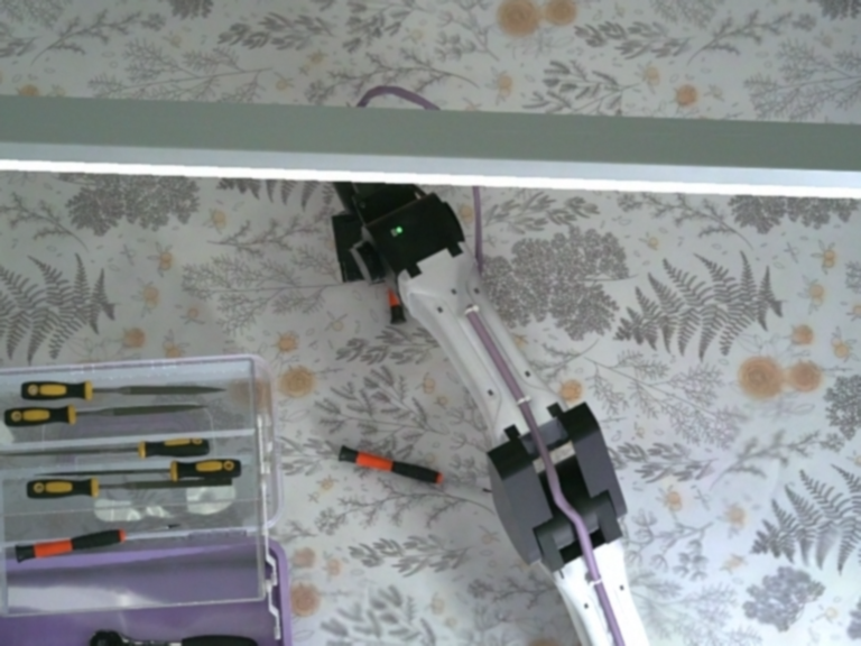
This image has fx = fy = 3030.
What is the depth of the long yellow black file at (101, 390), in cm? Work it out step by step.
True span ~ 17.5 cm
Endpoints: (21, 390), (225, 390)
Span in the image = 225 - 21 = 204 px
Depth = focal length * true span / span in the image = 3030 * 17.5 / 204 = 259.9 cm
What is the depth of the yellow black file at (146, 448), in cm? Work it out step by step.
True span ~ 14.7 cm
Endpoints: (38, 451), (209, 447)
Span in the image = sqrt((209 - 38)**2 + (451 - 447)**2) = 171 px
Depth = focal length * true span / span in the image = 3030 * 14.7 / 171 = 260.5 cm
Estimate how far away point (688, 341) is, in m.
2.775
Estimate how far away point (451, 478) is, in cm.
273.3
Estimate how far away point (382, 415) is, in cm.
274.3
